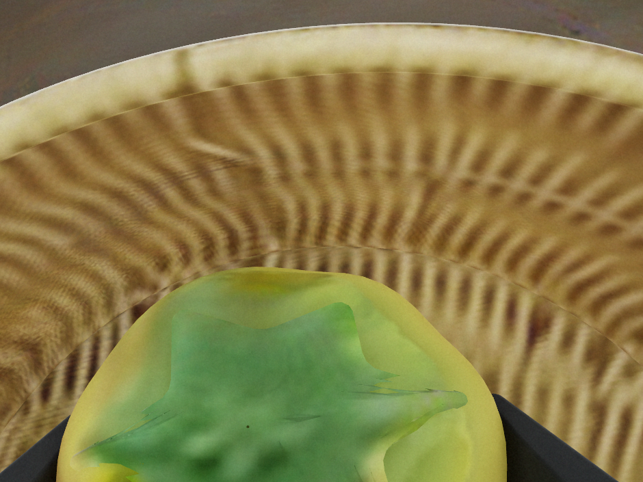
Estimate the extra distance from the camera to point x=303, y=91 compared with point x=311, y=424. (in centimetres) No need to be exact. Say it as you would aloud.
Answer:
three centimetres
Estimate the extra distance from the camera to point x=633, y=197 compared with point x=468, y=394. (in centimetres) No need to be exact. Say it as you would aloud.
Answer:
three centimetres
Estimate the extra distance from the camera to point x=299, y=243 compared with point x=254, y=286. (in centimetres) No need to be exact. Say it as you would aloud.
Answer:
eight centimetres
depth of point x=286, y=357
(in centimetres) No need to be exact. Say it as you would aloud.
Answer:
nine centimetres
